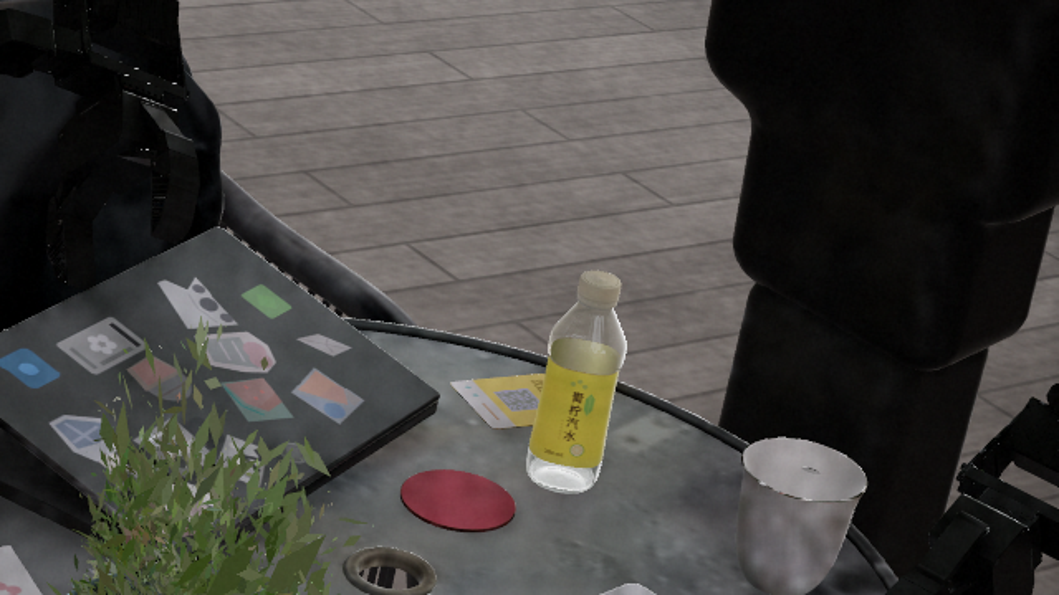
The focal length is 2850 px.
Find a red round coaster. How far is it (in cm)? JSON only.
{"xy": [459, 513], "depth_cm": 209.8}
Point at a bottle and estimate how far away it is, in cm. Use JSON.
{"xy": [576, 369], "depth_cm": 210.4}
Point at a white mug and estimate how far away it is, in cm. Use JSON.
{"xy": [811, 493], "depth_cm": 210.7}
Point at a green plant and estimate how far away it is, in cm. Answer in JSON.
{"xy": [189, 579], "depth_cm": 163.4}
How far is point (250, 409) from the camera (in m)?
2.098
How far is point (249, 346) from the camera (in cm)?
215.9
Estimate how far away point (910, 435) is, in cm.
230.6
